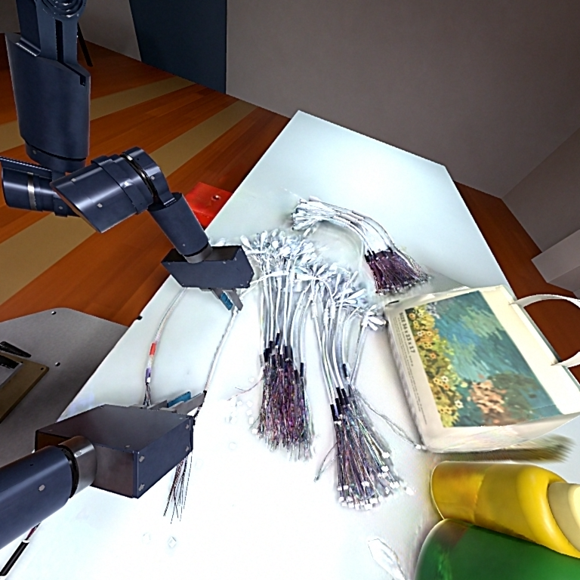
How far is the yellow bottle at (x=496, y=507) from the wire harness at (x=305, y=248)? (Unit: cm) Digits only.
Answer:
64.5
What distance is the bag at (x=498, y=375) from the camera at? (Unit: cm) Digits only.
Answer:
41.8
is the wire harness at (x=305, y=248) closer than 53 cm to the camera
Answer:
no
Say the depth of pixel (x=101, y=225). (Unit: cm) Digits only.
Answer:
26.9
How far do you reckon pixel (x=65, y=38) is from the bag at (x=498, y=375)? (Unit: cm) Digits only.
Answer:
88.2
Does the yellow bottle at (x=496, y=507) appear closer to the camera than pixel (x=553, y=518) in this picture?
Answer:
no
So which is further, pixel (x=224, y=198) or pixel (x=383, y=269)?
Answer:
pixel (x=224, y=198)
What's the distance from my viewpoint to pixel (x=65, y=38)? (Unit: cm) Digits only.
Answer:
30.7
